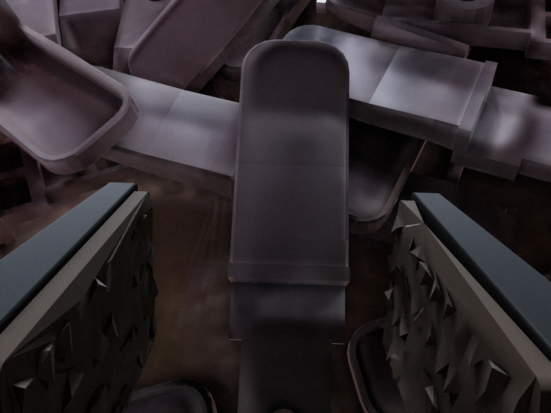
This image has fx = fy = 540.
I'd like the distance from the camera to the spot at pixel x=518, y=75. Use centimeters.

13.8 centimeters.

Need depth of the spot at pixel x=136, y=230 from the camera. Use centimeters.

7.0 centimeters.

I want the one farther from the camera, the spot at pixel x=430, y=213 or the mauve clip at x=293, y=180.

The mauve clip at x=293, y=180.

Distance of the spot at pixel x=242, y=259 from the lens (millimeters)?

92 millimeters.

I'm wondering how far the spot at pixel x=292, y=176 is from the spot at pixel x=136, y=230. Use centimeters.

3.4 centimeters.

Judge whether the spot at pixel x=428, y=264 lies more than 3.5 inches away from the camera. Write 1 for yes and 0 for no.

0

